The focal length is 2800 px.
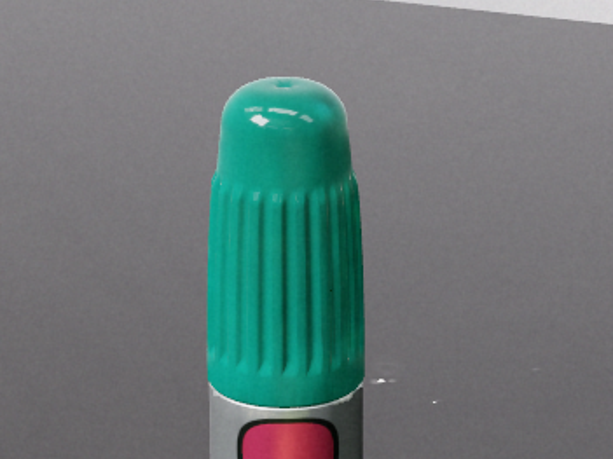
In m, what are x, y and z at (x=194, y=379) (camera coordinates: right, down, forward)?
(-0.021, 0.028, 0.528)

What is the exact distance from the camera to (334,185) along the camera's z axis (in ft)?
0.988

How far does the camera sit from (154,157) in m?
0.649

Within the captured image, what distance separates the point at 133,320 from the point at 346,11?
22.9cm

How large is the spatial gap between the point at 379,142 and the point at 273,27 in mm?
101

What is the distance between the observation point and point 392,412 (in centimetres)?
51.3

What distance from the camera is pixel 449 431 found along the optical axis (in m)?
0.505

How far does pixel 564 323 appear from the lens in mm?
553

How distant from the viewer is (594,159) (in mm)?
648

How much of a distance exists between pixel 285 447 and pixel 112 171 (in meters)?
0.337

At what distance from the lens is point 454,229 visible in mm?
604

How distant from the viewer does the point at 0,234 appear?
0.602m

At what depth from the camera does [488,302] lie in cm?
56.4

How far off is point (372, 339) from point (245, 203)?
247 mm

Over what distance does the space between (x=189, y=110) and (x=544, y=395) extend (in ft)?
0.616

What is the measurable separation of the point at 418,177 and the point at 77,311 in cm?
10.8

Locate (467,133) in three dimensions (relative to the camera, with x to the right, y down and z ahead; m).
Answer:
(0.038, -0.023, 0.666)

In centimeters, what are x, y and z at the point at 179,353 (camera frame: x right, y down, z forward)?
(-2.4, 2.4, 54.0)
